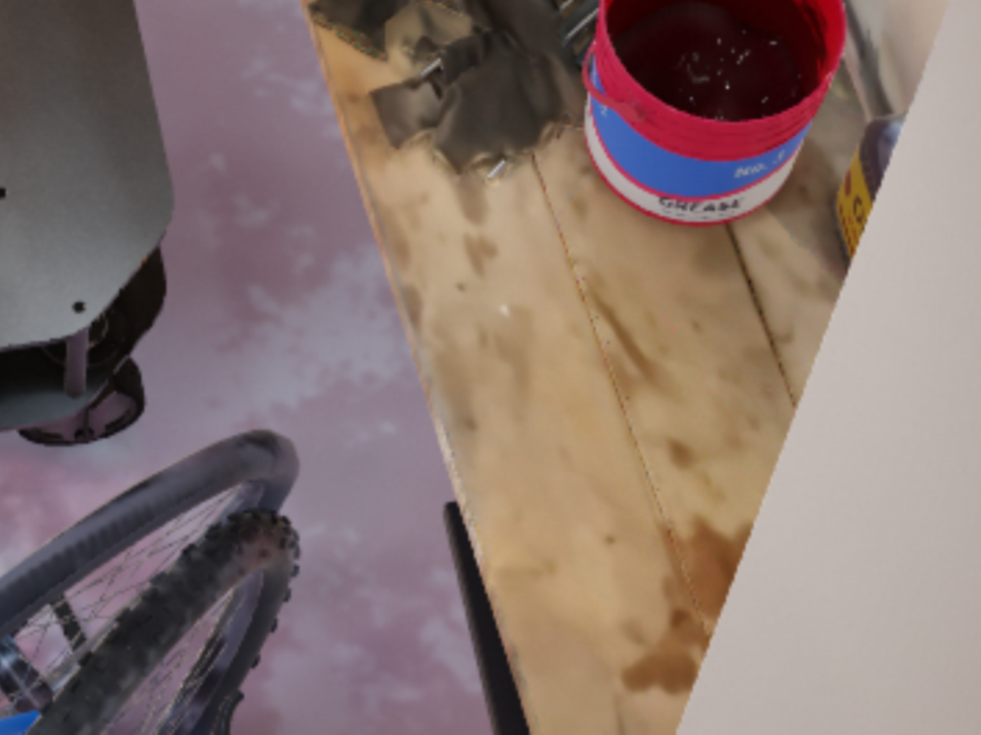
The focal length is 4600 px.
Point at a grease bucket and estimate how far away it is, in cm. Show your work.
Position in the image: (683, 37)
Edges: (595, 31), (820, 106)
Span in the image = √((820 − 595)² + (106 − 31)²) = 237 px
Physical span ≈ 19.0 cm
Distance = focal length × physical span ÷ span in the image = 4600 × 19.0 ÷ 237 = 368.8 cm
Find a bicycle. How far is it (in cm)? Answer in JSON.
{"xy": [81, 708], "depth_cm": 392.2}
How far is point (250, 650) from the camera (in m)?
4.434
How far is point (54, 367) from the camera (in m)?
4.543
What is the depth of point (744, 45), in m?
3.867
